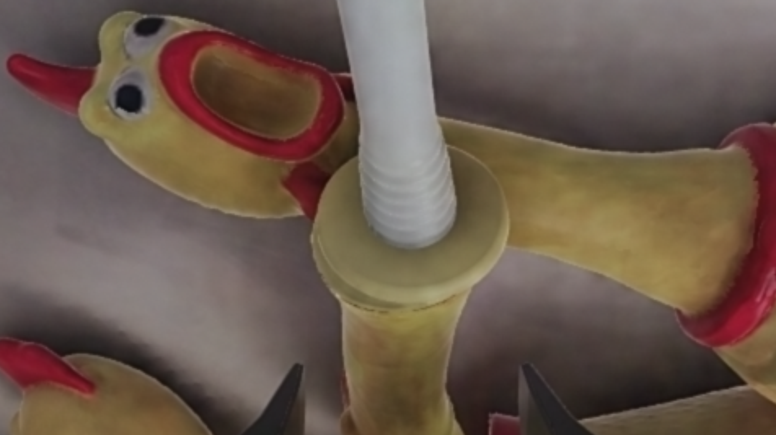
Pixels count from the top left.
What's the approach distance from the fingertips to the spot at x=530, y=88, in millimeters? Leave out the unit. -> 8
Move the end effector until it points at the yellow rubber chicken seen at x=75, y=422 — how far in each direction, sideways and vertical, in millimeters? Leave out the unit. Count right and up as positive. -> [-91, -17]
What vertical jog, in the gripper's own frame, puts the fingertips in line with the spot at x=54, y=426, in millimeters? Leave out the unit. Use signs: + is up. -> -19
